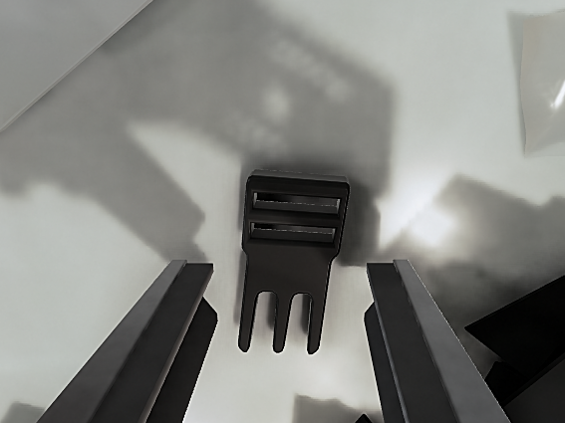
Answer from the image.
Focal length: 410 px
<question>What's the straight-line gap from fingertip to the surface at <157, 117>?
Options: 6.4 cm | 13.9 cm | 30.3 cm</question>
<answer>6.4 cm</answer>
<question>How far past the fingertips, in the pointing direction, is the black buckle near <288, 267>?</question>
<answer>0.7 cm</answer>
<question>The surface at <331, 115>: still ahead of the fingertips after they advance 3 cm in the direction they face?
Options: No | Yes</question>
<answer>No</answer>
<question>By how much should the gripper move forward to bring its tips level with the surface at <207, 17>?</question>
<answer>1.5 cm</answer>
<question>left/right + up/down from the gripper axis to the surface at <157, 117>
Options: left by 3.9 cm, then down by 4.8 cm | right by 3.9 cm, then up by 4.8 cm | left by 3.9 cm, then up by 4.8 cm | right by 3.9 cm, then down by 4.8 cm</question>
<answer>left by 3.9 cm, then up by 4.8 cm</answer>
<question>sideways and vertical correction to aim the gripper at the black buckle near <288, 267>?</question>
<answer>Left by 0.1 cm, then up by 0.3 cm</answer>
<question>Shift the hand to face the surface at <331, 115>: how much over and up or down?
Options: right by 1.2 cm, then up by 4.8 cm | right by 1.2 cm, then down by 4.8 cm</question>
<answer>right by 1.2 cm, then up by 4.8 cm</answer>
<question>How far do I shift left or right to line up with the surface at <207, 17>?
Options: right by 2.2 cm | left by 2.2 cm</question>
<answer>left by 2.2 cm</answer>
